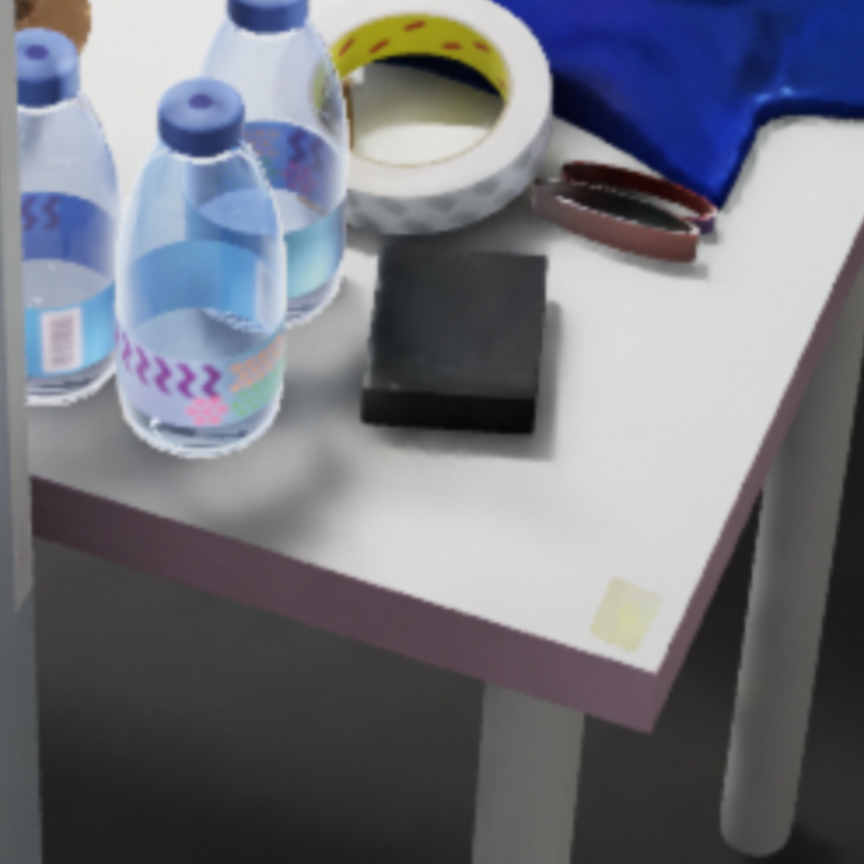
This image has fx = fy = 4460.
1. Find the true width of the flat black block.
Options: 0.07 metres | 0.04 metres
0.07 metres
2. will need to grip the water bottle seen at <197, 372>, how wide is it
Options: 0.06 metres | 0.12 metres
0.06 metres
